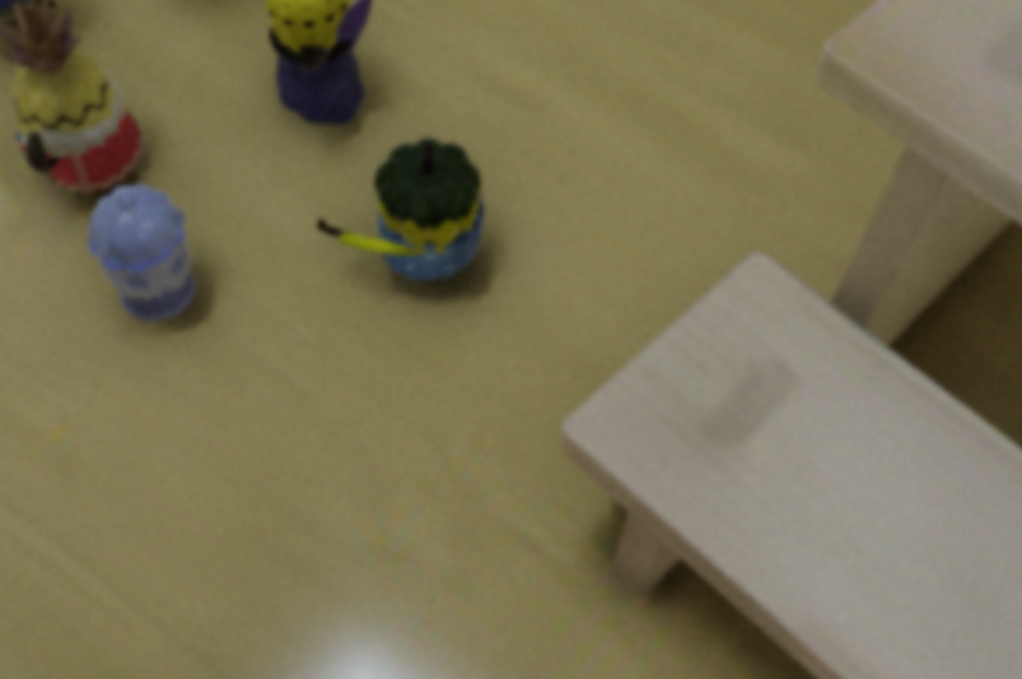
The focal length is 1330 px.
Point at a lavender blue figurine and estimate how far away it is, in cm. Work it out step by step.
Position in the image: (138, 246)
Edge pixels: (105, 275), (184, 229)
Size in the image = sqrt((184 - 105)**2 + (275 - 229)**2) = 91 px
Physical size ~ 2.3 cm
Distance from the camera = focal length * physical size / size in the image = 1330 * 2.3 / 91 = 33.6 cm
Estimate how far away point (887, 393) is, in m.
0.279
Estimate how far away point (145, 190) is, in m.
0.327
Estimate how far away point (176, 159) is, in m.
0.380
